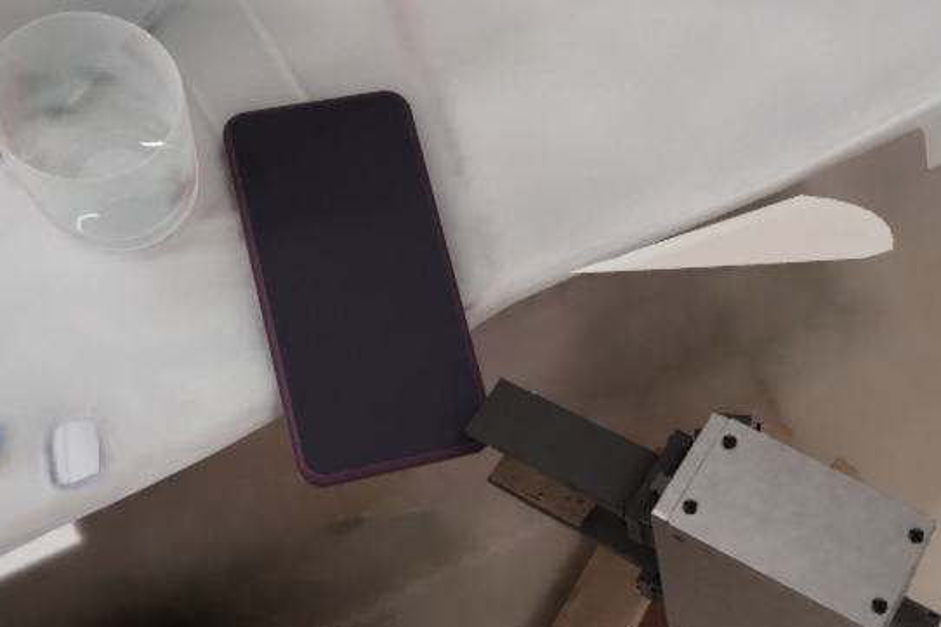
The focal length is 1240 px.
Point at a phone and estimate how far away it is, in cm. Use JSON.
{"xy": [351, 212], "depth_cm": 52.1}
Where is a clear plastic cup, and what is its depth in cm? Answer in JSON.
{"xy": [113, 169], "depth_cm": 50.8}
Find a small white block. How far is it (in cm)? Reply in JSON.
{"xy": [85, 454], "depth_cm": 48.1}
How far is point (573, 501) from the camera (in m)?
0.514
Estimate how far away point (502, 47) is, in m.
0.568
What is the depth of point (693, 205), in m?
0.567
